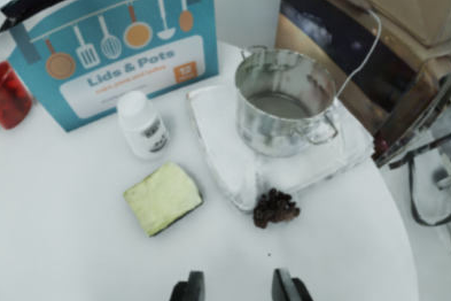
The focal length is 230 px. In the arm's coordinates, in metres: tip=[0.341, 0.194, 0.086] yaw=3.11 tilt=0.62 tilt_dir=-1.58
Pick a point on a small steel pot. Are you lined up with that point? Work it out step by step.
Small steel pot: pixel (277, 98)
Spot straight below the gripper: (235, 278)
Error right in the image: about 0.053 m
Error up in the image: about 0.196 m
Image right, in the arm's axes = (cos(yaw), sin(yaw)) = (cos(3.11), sin(3.11)) = (-1.000, 0.032)
Image up, in the arm's axes = (-sin(yaw), cos(yaw)) = (-0.032, -1.000)
Move = error right * image right + error up * image up = 0.053 * (-1.000, 0.032) + 0.196 * (-0.032, -1.000) = (-0.059, -0.194) m
New position = tip + move = (0.341, 0.194) + (-0.059, -0.194) = (0.282, 0.000) m
Length of the move = sqrt((-0.059)^2 + (-0.194)^2) = 0.203 m
Lined up (within 0.02 m)? 0.203 >= 0.02, so no
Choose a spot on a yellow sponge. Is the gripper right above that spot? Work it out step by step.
Yellow sponge: pixel (160, 187)
Spot straight below the gripper: (235, 278)
Error right in the image: about -0.067 m
Error up in the image: about 0.078 m
Image right, in the arm's axes = (cos(yaw), sin(yaw)) = (cos(3.11), sin(3.11)) = (-1.000, 0.032)
Image up, in the arm's axes = (-sin(yaw), cos(yaw)) = (-0.032, -1.000)
Move = error right * image right + error up * image up = -0.067 * (-1.000, 0.032) + 0.078 * (-0.032, -1.000) = (0.065, -0.080) m
New position = tip + move = (0.341, 0.194) + (0.065, -0.080) = (0.406, 0.114) m
Length of the move = sqrt(0.065^2 + (-0.080)^2) = 0.103 m
Lined up (within 0.02 m)? 0.103 >= 0.02, so no
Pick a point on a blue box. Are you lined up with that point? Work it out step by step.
Blue box: pixel (116, 24)
Spot straight below the gripper: (235, 278)
Error right in the image: about -0.115 m
Error up in the image: about 0.200 m
Image right, in the arm's axes = (cos(yaw), sin(yaw)) = (cos(3.11), sin(3.11)) = (-1.000, 0.032)
Image up, in the arm's axes = (-sin(yaw), cos(yaw)) = (-0.032, -1.000)
Move = error right * image right + error up * image up = -0.115 * (-1.000, 0.032) + 0.200 * (-0.032, -1.000) = (0.109, -0.204) m
New position = tip + move = (0.341, 0.194) + (0.109, -0.204) = (0.450, -0.010) m
Length of the move = sqrt(0.109^2 + (-0.204)^2) = 0.231 m
Lined up (within 0.02 m)? 0.231 >= 0.02, so no
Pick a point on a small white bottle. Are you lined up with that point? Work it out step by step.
Small white bottle: pixel (132, 109)
Spot straight below the gripper: (235, 278)
Error right in the image: about -0.089 m
Error up in the image: about 0.129 m
Image right, in the arm's axes = (cos(yaw), sin(yaw)) = (cos(3.11), sin(3.11)) = (-1.000, 0.032)
Image up, in the arm's axes = (-sin(yaw), cos(yaw)) = (-0.032, -1.000)
Move = error right * image right + error up * image up = -0.089 * (-1.000, 0.032) + 0.129 * (-0.032, -1.000) = (0.085, -0.132) m
New position = tip + move = (0.341, 0.194) + (0.085, -0.132) = (0.426, 0.062) m
Length of the move = sqrt(0.085^2 + (-0.132)^2) = 0.157 m
Lined up (within 0.02 m)? 0.157 >= 0.02, so no
